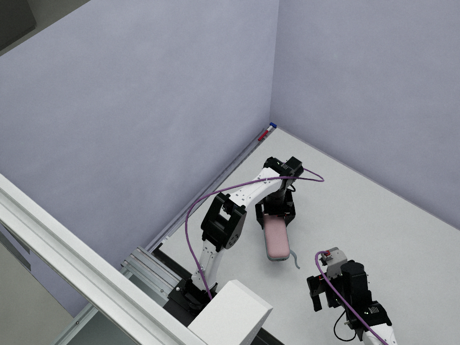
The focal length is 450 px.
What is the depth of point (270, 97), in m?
1.82
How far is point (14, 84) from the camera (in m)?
0.84
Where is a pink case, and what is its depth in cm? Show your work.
Position in the image: (274, 237)
Endpoints: (265, 244), (287, 237)
Size in pixels = √((287 − 265)² + (244 − 237)²) = 23 px
True size ≈ 7.4 cm
Distance = focal length × true size / size in pixels = 450 × 7.4 / 23 = 144.8 cm
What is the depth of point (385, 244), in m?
1.58
